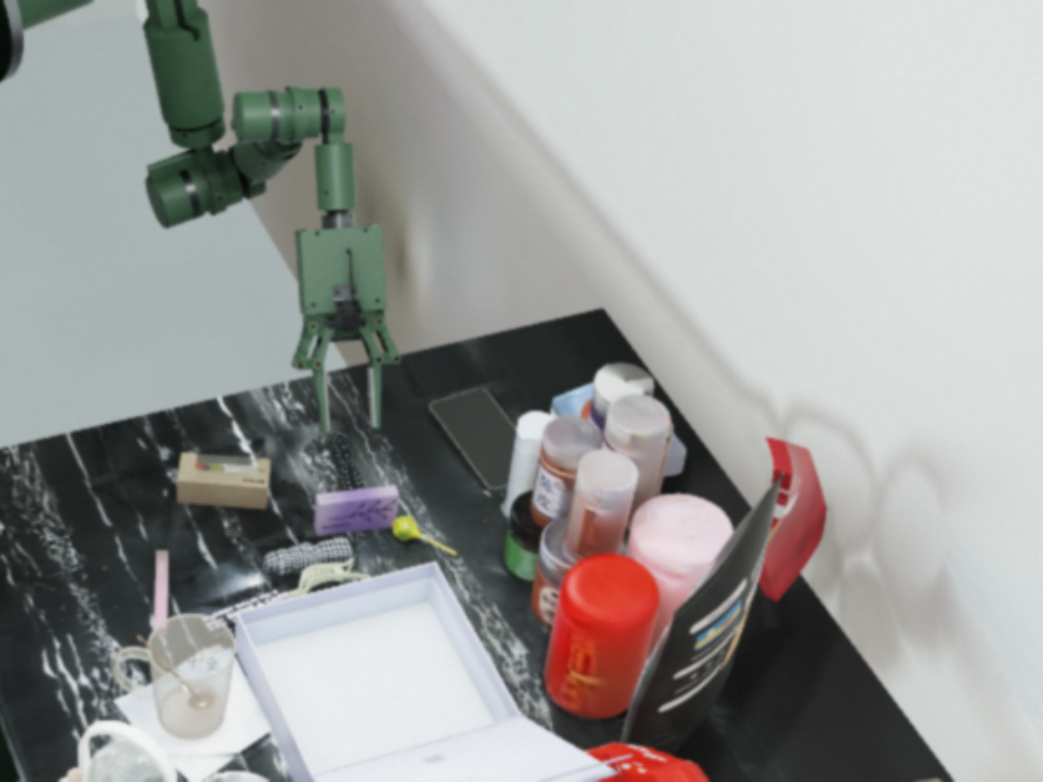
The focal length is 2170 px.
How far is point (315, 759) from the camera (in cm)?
217.2
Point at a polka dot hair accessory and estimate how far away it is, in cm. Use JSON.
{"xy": [343, 458], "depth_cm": 247.1}
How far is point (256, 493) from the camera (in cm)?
241.3
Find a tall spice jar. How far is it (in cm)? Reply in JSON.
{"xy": [603, 467], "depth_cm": 217.6}
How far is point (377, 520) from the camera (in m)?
2.408
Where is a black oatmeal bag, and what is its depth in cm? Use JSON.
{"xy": [674, 705], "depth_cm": 212.2}
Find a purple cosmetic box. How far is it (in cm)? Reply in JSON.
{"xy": [343, 507], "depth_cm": 238.2}
